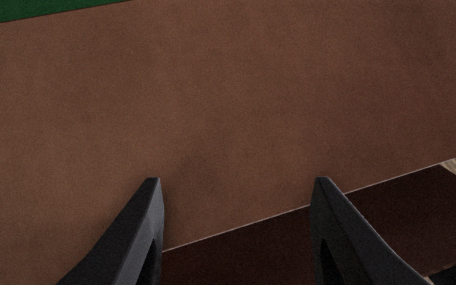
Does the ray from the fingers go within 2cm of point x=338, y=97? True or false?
false
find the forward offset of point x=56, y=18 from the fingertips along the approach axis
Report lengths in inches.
2.0in
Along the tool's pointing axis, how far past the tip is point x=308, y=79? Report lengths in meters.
0.042m
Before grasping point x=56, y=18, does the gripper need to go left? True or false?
true
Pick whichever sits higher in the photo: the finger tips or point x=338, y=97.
point x=338, y=97
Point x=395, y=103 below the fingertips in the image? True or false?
false
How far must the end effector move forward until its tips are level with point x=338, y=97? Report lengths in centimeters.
3.7cm
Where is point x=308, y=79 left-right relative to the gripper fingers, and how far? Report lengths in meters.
0.023m to the right
